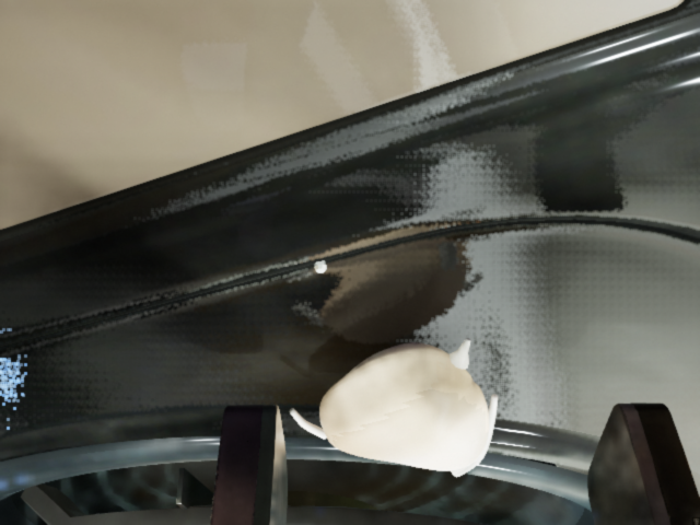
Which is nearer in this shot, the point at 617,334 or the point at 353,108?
the point at 353,108

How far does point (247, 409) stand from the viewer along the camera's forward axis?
0.10 metres

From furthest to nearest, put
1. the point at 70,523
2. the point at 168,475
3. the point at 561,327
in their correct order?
the point at 168,475, the point at 70,523, the point at 561,327

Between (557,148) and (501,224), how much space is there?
21 mm

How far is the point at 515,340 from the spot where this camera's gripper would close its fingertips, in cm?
2.4

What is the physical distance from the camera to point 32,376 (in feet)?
0.46

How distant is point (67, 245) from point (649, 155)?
0.07 metres

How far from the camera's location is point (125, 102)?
7.8cm

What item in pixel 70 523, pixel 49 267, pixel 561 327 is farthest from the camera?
pixel 70 523

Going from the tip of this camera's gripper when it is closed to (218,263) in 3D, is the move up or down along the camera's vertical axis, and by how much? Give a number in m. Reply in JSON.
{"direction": "up", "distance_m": 0.024}

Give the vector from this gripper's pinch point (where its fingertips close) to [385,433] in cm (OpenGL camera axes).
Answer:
(-0.7, -0.2, -0.5)

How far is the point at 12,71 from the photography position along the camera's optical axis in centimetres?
7.5

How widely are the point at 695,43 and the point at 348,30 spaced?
1.24 inches

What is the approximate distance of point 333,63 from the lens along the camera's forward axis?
0.244 ft

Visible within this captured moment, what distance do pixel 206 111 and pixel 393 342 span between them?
0.202ft

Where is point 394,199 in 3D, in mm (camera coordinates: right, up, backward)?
(5, 7, -88)

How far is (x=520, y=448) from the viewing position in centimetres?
16.6

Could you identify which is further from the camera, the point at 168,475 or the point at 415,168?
the point at 168,475

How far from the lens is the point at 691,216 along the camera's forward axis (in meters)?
0.09

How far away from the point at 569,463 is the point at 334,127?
12.0 centimetres

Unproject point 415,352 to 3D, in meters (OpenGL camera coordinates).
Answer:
(0.010, -0.013, -0.115)

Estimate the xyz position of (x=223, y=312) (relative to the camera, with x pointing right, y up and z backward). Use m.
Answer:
(-0.019, -0.008, -0.120)

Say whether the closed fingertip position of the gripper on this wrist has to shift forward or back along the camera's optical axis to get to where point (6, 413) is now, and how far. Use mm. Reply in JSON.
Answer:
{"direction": "forward", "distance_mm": 39}

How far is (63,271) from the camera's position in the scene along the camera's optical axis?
0.327ft

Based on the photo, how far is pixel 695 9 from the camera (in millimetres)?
70

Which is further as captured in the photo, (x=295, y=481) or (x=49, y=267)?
(x=295, y=481)

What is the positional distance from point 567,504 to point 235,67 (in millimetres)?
238
